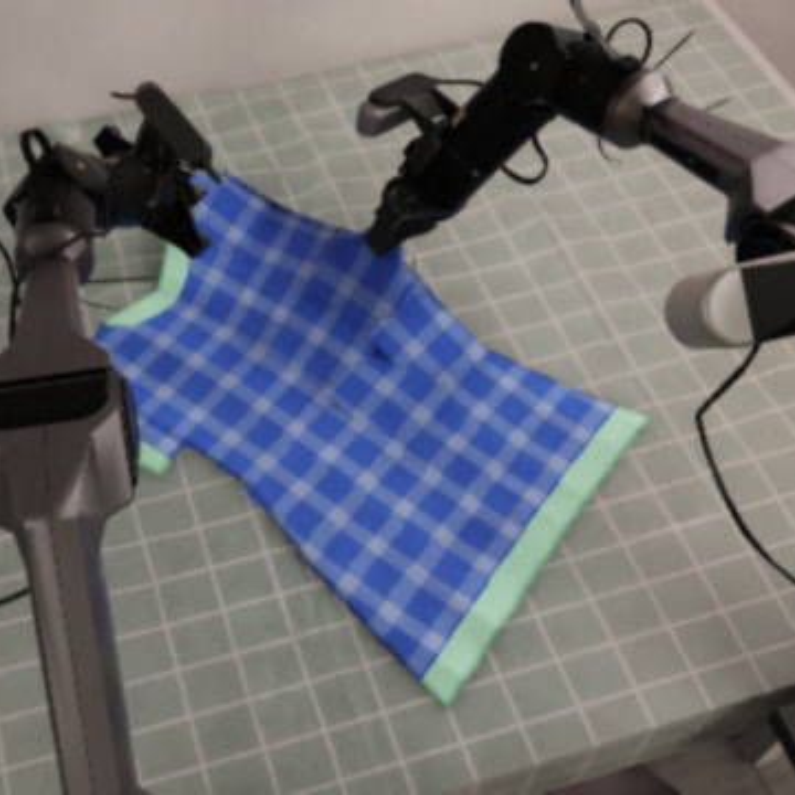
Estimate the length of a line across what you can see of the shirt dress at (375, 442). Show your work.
Physical span ≈ 44.5 cm
Edge pixels: (156, 290), (546, 562)
Span in the image = sqrt((546 - 156)^2 + (562 - 290)^2) = 475 px
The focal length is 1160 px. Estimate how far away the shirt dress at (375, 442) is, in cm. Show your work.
Depth = focal length * physical span / span in the image = 1160 * 44.5 / 475 = 108.7 cm
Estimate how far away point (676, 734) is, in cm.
89.8
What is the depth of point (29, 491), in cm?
65.7
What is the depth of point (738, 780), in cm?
157.8
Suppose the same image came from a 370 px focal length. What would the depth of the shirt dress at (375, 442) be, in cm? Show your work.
Depth = focal length * physical span / span in the image = 370 * 44.5 / 475 = 34.7 cm
